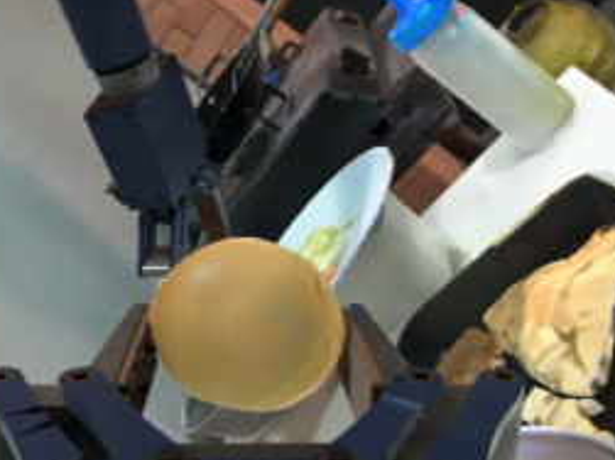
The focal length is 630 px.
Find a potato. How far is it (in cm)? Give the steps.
Pixel: (273, 356)
Endpoints: (159, 355), (335, 296)
Size in pixels = √((335 − 159)² + (355 − 296)²) = 186 px
Actual size ≈ 5.4 cm
Depth = focal length × actual size ÷ size in pixels = 630 × 5.4 ÷ 186 = 18.3 cm
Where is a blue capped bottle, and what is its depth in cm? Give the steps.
Pixel: (491, 72)
Endpoints: (436, 29), (558, 132)
Size in pixels = √((558 − 436)² + (132 − 29)²) = 160 px
Actual size ≈ 14.7 cm
Depth = focal length × actual size ÷ size in pixels = 630 × 14.7 ÷ 160 = 57.9 cm
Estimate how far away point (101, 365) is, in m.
0.16
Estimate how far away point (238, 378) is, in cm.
17.6
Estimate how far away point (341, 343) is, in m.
0.18
